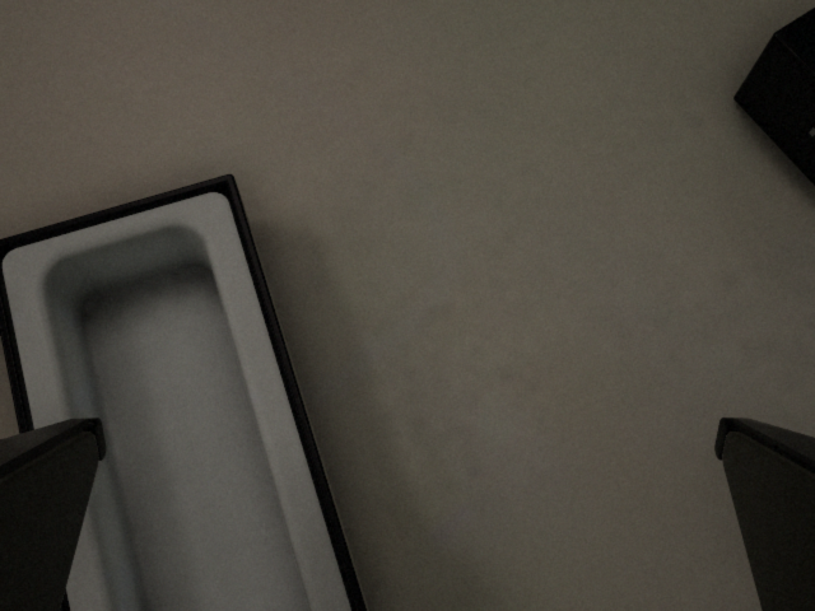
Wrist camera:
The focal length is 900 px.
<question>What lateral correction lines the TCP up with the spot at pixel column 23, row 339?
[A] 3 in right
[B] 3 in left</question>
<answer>B</answer>
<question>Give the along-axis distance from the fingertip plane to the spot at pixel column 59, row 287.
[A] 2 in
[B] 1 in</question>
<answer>A</answer>
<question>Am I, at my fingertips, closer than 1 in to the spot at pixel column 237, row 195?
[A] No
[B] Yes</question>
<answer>A</answer>
